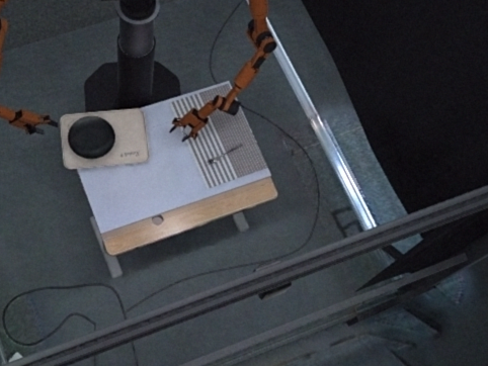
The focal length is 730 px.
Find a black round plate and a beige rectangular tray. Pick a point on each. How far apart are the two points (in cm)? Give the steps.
Black round plate: pixel (94, 144), depth ≈ 318.5 cm
Beige rectangular tray: pixel (124, 125), depth ≈ 323.4 cm
Gap in the image plane ≈ 15.2 cm
Depth gap = 323.4 - 318.5 = 4.9 cm
Distance = sqrt(gap in the image plane^2 + depth gap^2) = sqrt(15.2^2 + 4.9^2) = 16.0 cm
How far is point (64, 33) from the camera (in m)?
4.057
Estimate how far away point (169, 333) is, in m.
3.580
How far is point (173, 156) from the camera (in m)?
3.211
